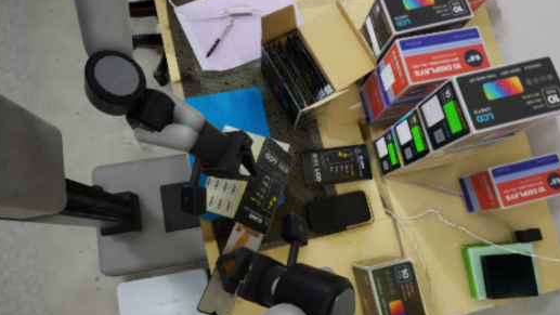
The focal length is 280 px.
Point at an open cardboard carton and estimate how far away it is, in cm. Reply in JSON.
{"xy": [347, 60], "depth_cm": 60.8}
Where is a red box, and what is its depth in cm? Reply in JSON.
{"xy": [481, 185], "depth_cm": 63.8}
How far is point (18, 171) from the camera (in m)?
0.410
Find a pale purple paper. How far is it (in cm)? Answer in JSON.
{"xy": [236, 39], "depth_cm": 72.0}
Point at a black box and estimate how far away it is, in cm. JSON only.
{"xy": [455, 101], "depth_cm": 43.0}
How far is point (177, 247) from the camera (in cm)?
115.8
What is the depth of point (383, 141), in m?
0.654
